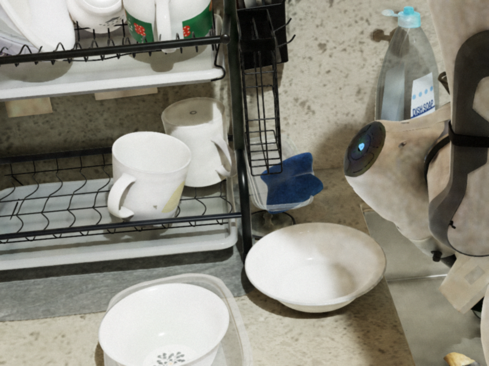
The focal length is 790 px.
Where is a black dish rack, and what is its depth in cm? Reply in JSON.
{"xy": [261, 28], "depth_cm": 112.3}
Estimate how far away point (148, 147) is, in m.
1.121
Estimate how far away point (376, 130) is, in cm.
85.6
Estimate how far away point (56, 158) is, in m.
1.268
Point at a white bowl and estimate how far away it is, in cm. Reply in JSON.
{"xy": [137, 320], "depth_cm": 94.6}
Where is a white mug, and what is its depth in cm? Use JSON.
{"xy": [151, 170], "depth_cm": 113.7}
